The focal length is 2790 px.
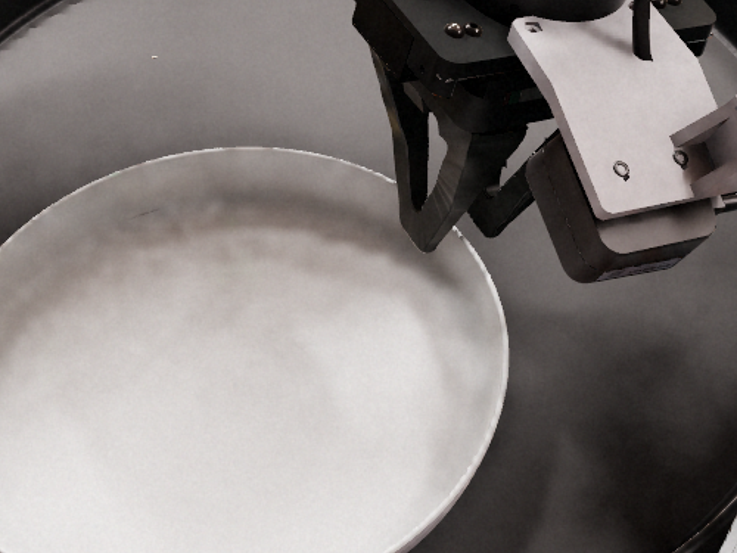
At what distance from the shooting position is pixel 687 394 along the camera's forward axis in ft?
2.91

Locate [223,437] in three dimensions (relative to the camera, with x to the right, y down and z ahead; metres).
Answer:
(-0.046, 0.051, 0.890)

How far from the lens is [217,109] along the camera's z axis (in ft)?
3.23

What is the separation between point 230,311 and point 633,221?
0.588 feet

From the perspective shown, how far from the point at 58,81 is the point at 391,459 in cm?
21.2

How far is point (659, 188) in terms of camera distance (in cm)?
79.2

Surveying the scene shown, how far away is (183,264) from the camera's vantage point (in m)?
0.94

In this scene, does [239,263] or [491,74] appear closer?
[491,74]

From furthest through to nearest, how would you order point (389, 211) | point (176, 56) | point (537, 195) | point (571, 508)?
point (176, 56) → point (389, 211) → point (571, 508) → point (537, 195)

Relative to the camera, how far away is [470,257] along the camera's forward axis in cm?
90.2

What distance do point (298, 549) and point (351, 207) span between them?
134 millimetres

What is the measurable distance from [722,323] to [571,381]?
0.05 metres

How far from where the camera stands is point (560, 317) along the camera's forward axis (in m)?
0.91

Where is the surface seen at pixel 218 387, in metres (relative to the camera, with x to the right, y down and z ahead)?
(-0.048, 0.036, 0.903)

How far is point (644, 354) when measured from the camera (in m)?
0.90

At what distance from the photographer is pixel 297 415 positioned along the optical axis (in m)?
0.89
